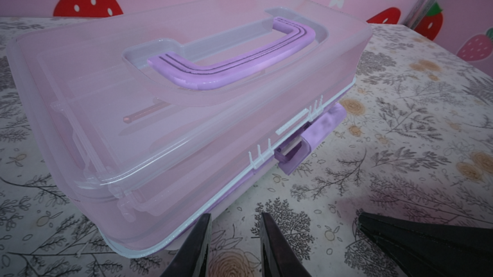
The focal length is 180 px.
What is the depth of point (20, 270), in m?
0.140
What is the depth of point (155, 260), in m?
0.150
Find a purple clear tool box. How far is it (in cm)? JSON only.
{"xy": [159, 111], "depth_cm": 7.7}
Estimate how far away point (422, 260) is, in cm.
11.0
